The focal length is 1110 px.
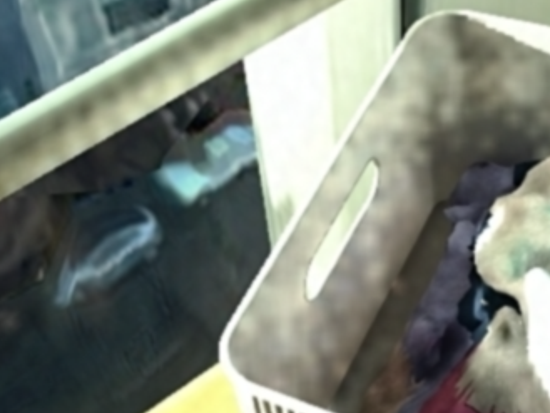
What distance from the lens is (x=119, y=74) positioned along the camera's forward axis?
62.3 cm

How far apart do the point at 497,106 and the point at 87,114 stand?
0.258 meters

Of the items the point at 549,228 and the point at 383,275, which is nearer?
the point at 549,228

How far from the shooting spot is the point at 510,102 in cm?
69.6

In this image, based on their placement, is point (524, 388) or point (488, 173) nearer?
point (524, 388)

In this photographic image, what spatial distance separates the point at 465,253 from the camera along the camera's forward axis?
0.651 metres

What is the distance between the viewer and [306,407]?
49.4 centimetres

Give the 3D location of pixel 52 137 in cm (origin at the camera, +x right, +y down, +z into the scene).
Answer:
(-12.2, -3.8, 60.4)

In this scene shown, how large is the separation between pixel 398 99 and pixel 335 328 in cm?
14.0

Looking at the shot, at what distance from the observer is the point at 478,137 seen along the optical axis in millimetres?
726

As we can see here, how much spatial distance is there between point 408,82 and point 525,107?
7.9 cm

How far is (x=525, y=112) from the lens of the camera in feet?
2.284

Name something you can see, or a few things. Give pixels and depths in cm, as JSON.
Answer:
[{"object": "dark purple-grey cloth", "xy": [437, 341], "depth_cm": 62.9}, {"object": "brownish cloth", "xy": [388, 383], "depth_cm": 66.2}]

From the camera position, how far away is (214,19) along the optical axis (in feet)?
2.125

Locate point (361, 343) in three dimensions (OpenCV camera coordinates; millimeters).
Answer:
(54, 86, 701)

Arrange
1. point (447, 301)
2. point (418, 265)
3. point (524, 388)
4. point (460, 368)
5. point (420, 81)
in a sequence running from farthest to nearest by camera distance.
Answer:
point (418, 265)
point (420, 81)
point (447, 301)
point (460, 368)
point (524, 388)

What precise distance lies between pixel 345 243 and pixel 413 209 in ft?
0.351

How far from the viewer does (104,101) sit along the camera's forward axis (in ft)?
2.021
